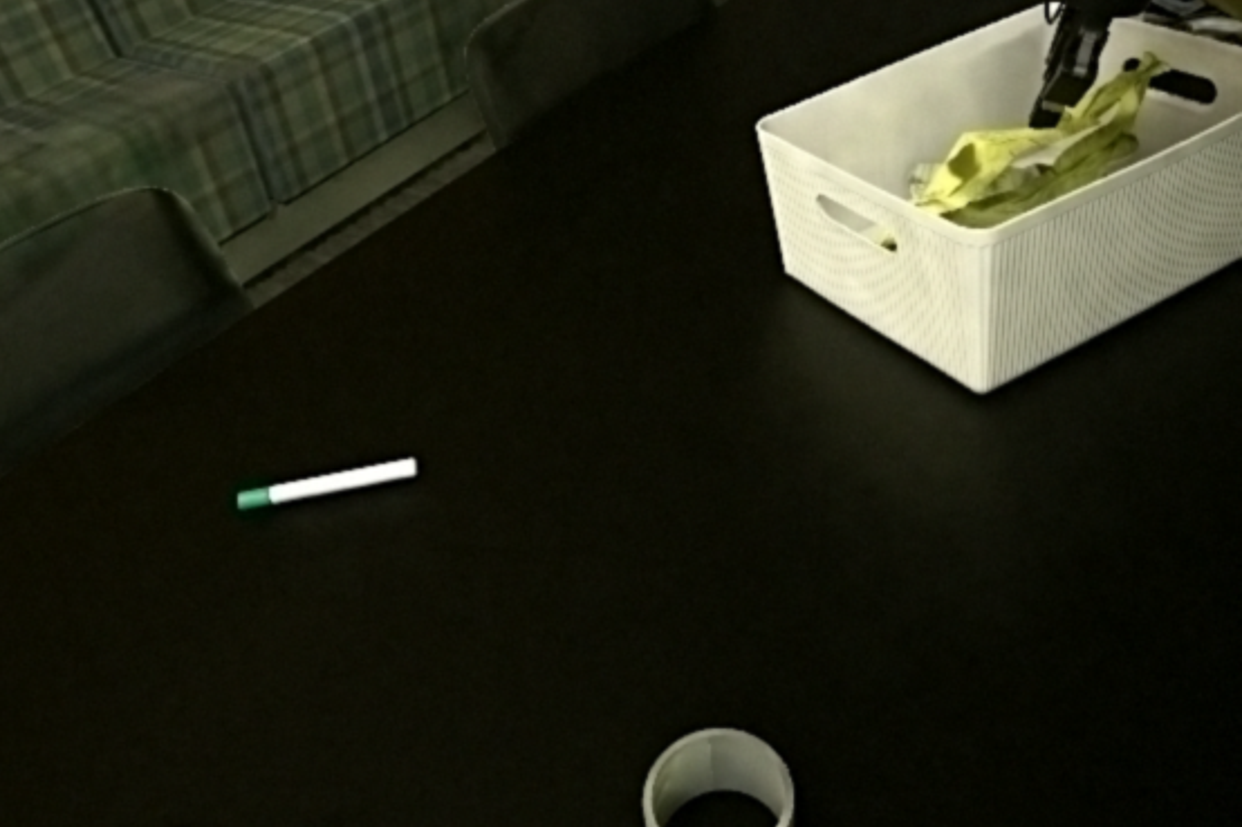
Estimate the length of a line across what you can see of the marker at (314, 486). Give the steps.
Actual size: about 15.7 cm
Edges: (238, 502), (416, 466)
Size in pixels = sqrt((416 - 238)^2 + (502 - 466)^2) = 182 px
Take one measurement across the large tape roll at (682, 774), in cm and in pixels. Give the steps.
Actual size: about 8.2 cm
Edges: (645, 782), (791, 782)
Size in pixels = 791 - 645 = 146 px
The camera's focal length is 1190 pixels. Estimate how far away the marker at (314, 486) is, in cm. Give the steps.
Distance from the camera = focal length * actual size / size in pixels = 1190 * 15.7 / 182 = 102.7 cm
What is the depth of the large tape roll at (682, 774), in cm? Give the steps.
Distance from the camera = focal length * actual size / size in pixels = 1190 * 8.2 / 146 = 66.8 cm
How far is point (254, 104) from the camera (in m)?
2.61
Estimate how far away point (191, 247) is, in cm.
147.8
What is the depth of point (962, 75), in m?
1.20
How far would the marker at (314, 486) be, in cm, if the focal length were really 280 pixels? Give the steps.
Distance from the camera = focal length * actual size / size in pixels = 280 * 15.7 / 182 = 24.2 cm
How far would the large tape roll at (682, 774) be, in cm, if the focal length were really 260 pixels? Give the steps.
Distance from the camera = focal length * actual size / size in pixels = 260 * 8.2 / 146 = 14.6 cm
